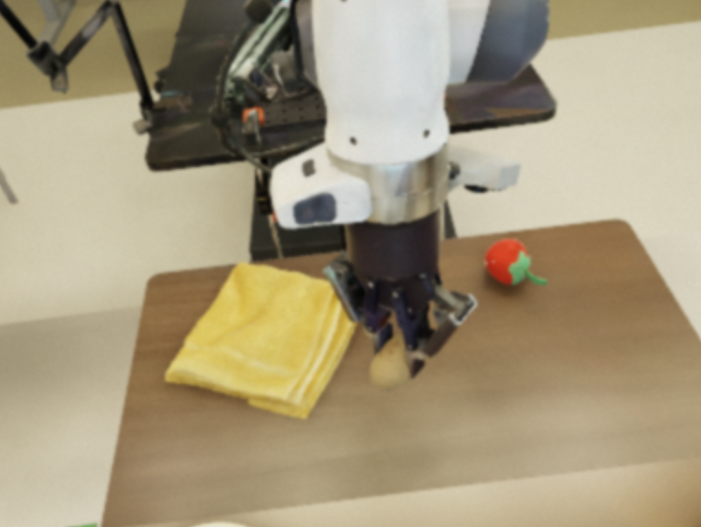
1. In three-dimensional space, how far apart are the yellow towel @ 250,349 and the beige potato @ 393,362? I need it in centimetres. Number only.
19.7
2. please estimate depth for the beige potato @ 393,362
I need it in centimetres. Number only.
55.2
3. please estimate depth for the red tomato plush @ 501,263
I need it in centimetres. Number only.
72.4
